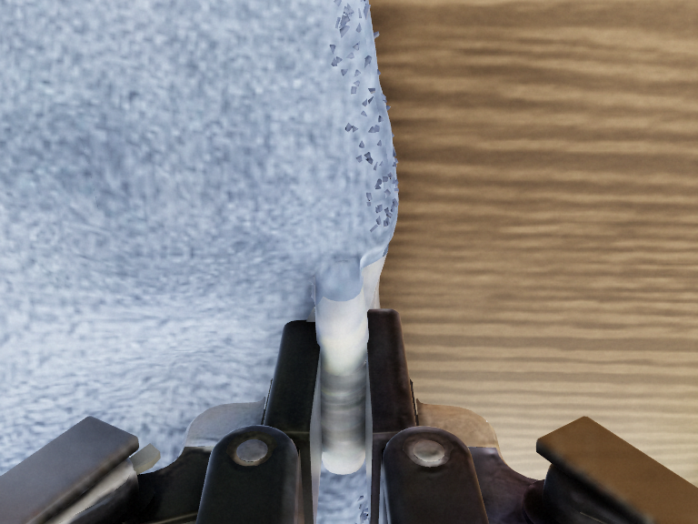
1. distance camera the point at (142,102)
It's roughly 11.5 cm from the lens.
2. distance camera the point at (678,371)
It's roughly 18.0 cm from the lens.
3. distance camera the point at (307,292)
It's roughly 13.9 cm from the lens.
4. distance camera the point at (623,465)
It's roughly 9.9 cm from the lens.
